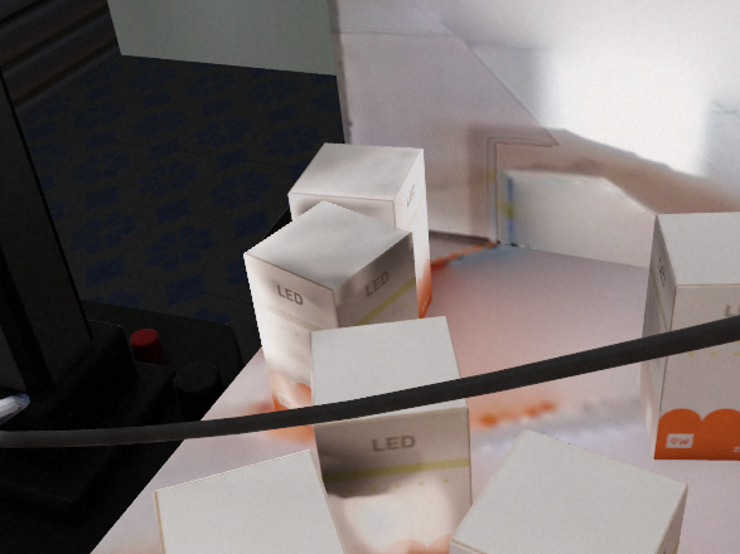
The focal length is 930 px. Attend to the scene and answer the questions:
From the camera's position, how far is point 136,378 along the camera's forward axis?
106.7cm

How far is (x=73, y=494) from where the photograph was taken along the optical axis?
931mm

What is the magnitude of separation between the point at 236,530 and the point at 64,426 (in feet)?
2.473

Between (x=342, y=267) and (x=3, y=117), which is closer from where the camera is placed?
(x=342, y=267)

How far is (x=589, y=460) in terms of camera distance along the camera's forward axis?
10.49 inches

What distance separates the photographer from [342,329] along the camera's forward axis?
0.327m

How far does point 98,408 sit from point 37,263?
18.9 centimetres

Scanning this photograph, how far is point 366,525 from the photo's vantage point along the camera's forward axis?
1.034 feet

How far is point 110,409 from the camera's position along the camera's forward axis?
1.024m

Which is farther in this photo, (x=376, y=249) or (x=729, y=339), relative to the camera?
(x=376, y=249)

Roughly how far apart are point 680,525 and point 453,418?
0.072 metres

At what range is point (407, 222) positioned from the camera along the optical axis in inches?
16.52

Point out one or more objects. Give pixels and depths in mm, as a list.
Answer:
- long black cord [706,336]: 160 mm

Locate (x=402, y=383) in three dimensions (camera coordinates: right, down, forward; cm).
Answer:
(1.1, 3.4, 30.0)

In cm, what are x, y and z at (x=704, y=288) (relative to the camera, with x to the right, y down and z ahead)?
(11.6, 0.4, 32.9)

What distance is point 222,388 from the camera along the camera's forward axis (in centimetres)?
104.4

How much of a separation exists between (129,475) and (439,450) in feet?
2.497

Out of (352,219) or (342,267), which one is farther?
(352,219)
